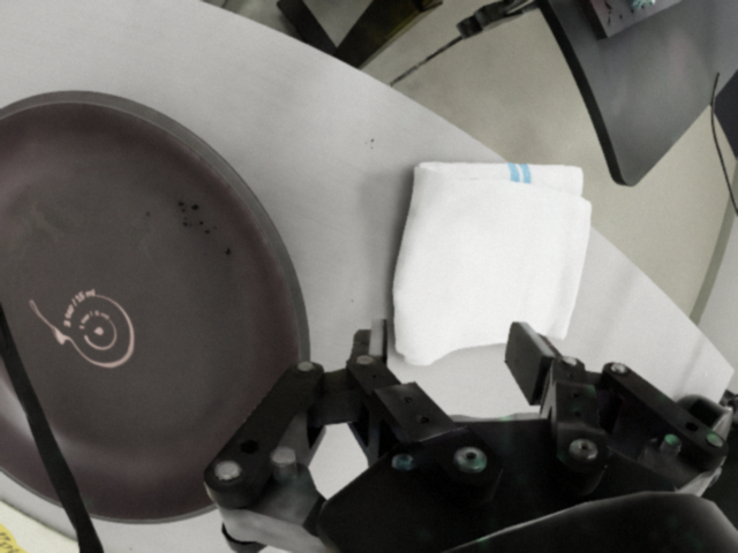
The spot at [683, 470] is how far from the spot at [682, 57], in cm? Roughly 46.9 cm
the spot at [683, 470] further than 4 cm from cam Yep
Please tell me the depth of the white dish cloth located at [457, 280] as seen from the camera. Use cm. Roughly 28.1 cm
